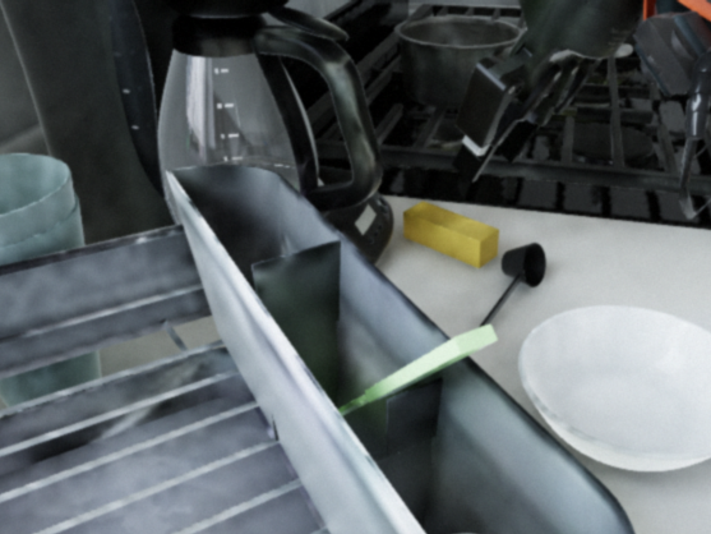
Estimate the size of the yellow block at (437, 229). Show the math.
Real span ≈ 8.9 cm
Opposite edges: (403, 216), (497, 252)
Span in pixels = √((497 - 403)² + (252 - 216)²) = 101 px
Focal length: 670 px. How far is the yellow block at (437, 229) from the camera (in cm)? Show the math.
Depth = focal length · real span / span in pixels = 670 · 8.9 / 101 = 59.0 cm
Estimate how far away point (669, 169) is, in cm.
64.3
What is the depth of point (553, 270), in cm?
55.7
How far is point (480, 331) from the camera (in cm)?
18.1
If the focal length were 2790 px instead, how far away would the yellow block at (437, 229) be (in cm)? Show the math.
Depth = focal length · real span / span in pixels = 2790 · 8.9 / 101 = 245.9 cm
